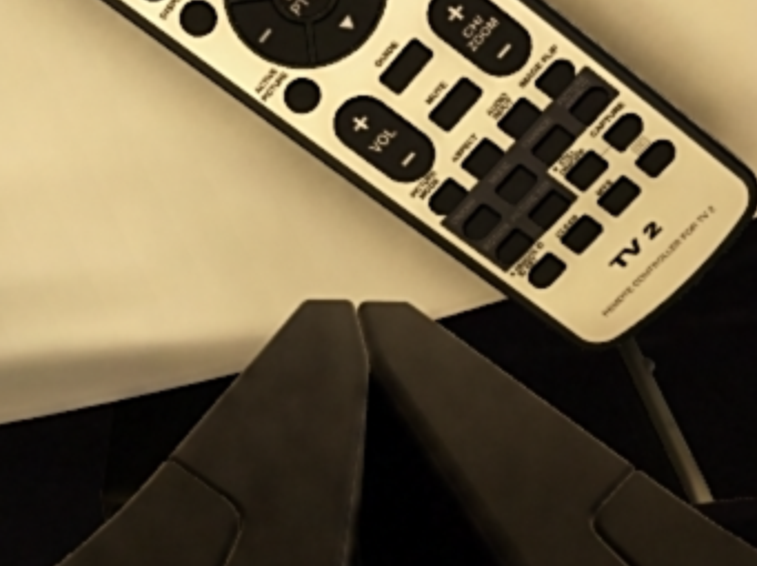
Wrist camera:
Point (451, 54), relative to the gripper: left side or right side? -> right
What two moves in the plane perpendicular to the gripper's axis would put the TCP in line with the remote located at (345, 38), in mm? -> right: 10 millimetres and down: 18 millimetres
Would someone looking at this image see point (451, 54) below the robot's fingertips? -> no
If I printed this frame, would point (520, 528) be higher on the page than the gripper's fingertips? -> no
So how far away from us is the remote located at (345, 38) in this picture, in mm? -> 256 millimetres
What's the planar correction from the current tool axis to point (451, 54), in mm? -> right: 31 millimetres and down: 21 millimetres
